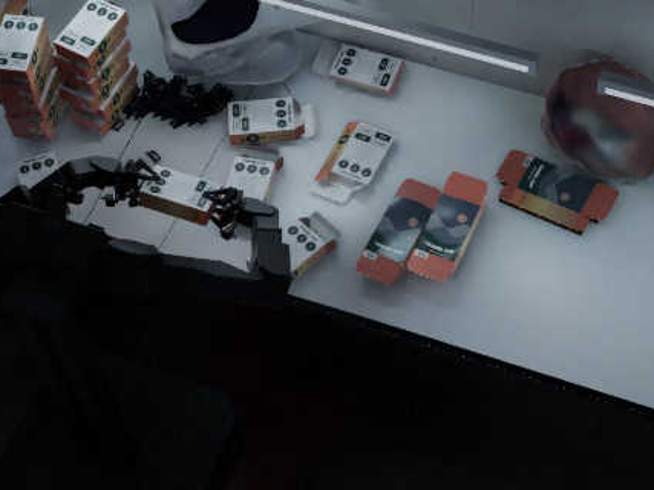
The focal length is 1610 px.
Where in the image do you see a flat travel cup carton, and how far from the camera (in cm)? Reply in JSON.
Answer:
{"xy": [565, 192], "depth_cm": 447.6}

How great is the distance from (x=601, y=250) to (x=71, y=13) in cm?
179.3

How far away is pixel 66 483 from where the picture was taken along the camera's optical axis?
15.349 feet

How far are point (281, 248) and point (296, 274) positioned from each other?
365 millimetres

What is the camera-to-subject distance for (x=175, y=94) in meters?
4.723

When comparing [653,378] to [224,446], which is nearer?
[653,378]

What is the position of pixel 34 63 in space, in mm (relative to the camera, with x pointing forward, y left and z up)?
(4495, 816, 507)

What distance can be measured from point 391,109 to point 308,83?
0.265 meters

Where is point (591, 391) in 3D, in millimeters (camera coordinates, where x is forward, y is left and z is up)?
(4180, -687, -379)

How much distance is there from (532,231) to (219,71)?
0.988m

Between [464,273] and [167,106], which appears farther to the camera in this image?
[167,106]

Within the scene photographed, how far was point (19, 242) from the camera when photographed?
3.837 metres

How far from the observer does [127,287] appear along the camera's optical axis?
379.8 cm

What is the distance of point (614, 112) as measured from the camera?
426.3 centimetres

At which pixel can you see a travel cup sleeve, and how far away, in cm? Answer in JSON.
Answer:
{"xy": [464, 192], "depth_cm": 445.1}

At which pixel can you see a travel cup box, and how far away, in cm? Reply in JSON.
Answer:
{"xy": [97, 32], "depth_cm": 448.8}

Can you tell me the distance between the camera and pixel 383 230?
442.3 centimetres

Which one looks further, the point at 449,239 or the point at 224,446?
the point at 224,446

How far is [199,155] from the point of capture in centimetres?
465.4

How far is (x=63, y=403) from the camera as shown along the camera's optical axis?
4.369 m
